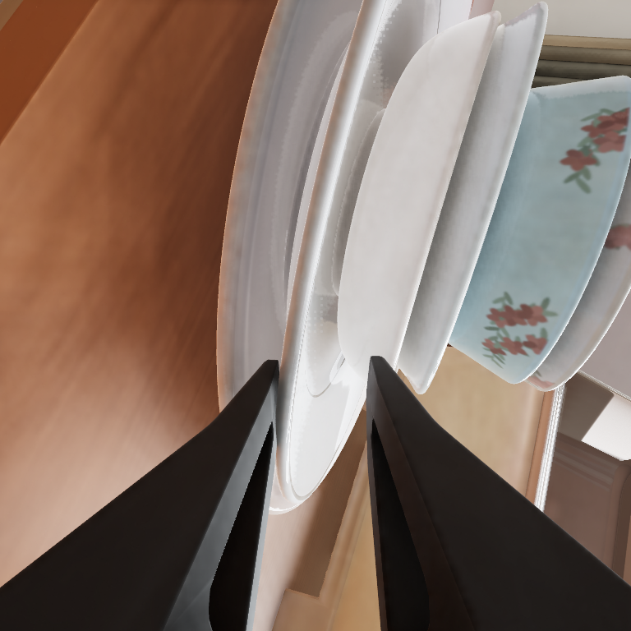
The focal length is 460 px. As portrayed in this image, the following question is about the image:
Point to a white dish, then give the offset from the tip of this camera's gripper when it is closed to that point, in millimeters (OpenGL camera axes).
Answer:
(432, 115), offset (30, 70, -11)

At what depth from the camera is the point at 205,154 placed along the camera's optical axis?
0.13 metres

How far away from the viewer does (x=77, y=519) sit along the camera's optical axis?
0.12m

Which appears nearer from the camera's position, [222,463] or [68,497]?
[222,463]

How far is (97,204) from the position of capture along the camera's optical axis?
3.85 inches

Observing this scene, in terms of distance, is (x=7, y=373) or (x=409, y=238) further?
(x=409, y=238)

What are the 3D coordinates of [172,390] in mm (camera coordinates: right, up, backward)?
(-44, -23, -142)

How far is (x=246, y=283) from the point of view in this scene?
11.3 centimetres

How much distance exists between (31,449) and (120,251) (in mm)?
47

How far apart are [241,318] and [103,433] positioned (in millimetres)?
46

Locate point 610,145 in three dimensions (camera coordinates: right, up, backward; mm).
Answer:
(82, 47, -127)

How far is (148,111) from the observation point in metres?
0.10

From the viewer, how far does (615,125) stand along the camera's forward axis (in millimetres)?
129

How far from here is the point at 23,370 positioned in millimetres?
91

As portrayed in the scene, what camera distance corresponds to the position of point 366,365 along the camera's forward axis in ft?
0.53

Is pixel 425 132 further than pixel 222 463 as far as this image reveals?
Yes

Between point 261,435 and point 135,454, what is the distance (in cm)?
6.2
